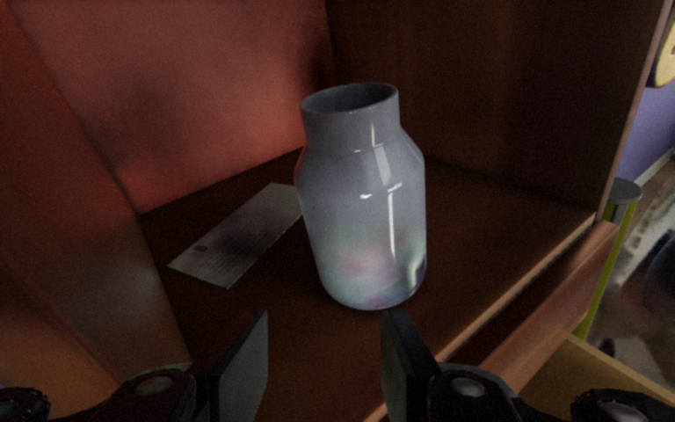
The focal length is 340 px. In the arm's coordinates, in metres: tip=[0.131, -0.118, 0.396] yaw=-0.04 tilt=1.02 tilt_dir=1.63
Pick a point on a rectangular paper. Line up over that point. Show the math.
Rectangular paper: pixel (264, 220)
Where the gripper would land: below the picture
Gap right in the picture: about -0.096 m
Gap up in the picture: about 0.243 m
Picture right, in the arm's axes = (cos(yaw), sin(yaw)) = (cos(-0.04), sin(-0.04)) = (0.999, -0.040)
Picture up, in the arm's axes = (-sin(yaw), cos(yaw)) = (0.040, 0.999)
Move = gap right * picture right + gap up * picture up = -0.096 * (0.999, -0.040) + 0.243 * (0.040, 0.999) = (-0.086, 0.247) m
Goal = tip + move = (0.131, -0.118) + (-0.086, 0.247) = (0.045, 0.129) m
Length of the move = sqrt((-0.086)^2 + 0.247^2) = 0.262 m
Lined up already (within 0.02 m)? 0.262 >= 0.02, so no
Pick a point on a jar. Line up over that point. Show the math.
Jar: pixel (363, 203)
Where the gripper would land: below the picture
Gap right in the picture: about 0.017 m
Gap up in the picture: about 0.103 m
Picture right, in the arm's axes = (cos(yaw), sin(yaw)) = (cos(-0.04), sin(-0.04)) = (0.999, -0.040)
Picture up, in the arm's axes = (-sin(yaw), cos(yaw)) = (0.040, 0.999)
Move = gap right * picture right + gap up * picture up = 0.017 * (0.999, -0.040) + 0.103 * (0.040, 0.999) = (0.021, 0.102) m
Goal = tip + move = (0.131, -0.118) + (0.021, 0.102) = (0.152, -0.016) m
Length of the move = sqrt(0.021^2 + 0.102^2) = 0.104 m
Lined up already (within 0.02 m)? 0.104 >= 0.02, so no
